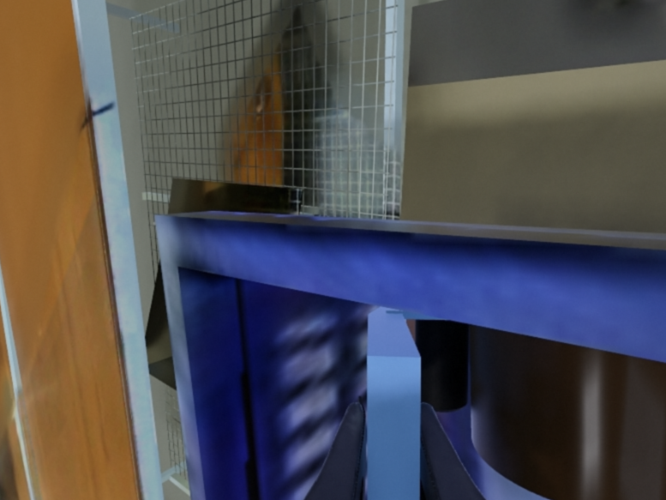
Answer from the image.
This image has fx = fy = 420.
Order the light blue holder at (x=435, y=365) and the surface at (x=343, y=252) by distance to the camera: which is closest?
the surface at (x=343, y=252)
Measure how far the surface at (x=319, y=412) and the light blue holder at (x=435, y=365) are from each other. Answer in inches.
approx. 2.1 inches
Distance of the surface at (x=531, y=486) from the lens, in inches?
approx. 4.6 inches
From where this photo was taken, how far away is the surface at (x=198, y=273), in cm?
approx. 13.4 centimeters
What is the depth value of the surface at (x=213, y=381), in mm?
approx. 140 millimeters
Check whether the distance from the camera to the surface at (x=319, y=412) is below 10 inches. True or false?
true
